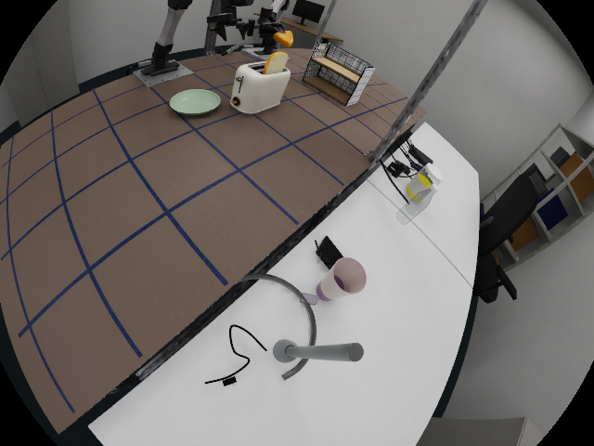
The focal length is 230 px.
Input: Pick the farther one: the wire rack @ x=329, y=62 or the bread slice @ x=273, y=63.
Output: wire rack
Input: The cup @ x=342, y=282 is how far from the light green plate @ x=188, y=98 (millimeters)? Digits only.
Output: 857
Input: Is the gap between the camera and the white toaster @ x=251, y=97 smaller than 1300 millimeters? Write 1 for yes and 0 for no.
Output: 1
